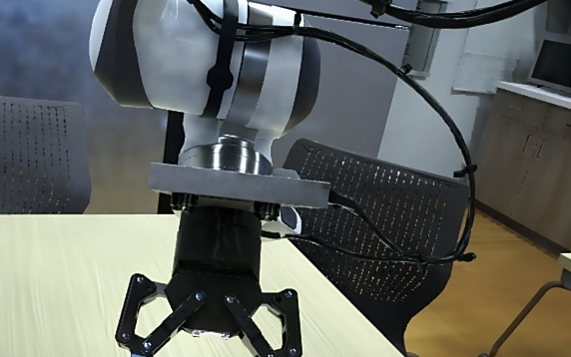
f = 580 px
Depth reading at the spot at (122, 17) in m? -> 0.40 m
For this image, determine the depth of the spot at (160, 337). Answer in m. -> 0.45 m
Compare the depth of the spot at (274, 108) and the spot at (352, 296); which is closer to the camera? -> the spot at (274, 108)
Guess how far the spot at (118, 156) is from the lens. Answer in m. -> 2.15 m
